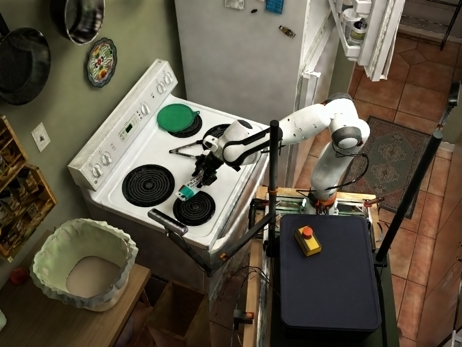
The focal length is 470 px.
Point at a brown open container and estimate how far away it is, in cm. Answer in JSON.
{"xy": [190, 304], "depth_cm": 216.4}
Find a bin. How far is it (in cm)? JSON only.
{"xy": [91, 249], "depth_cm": 193.0}
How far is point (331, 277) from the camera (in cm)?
187.7
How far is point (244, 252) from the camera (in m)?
2.964
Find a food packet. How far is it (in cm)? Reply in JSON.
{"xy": [189, 185], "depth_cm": 201.8}
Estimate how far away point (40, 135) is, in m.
1.825
